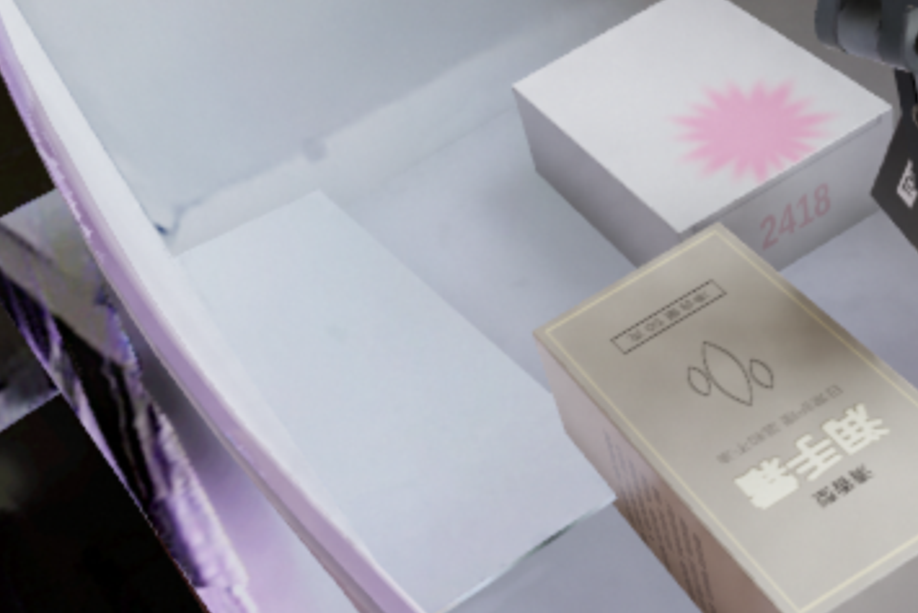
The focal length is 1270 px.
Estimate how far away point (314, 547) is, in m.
0.15
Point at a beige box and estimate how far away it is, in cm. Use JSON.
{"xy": [849, 536], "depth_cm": 22.7}
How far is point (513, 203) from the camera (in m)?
0.37
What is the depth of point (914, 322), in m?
0.31
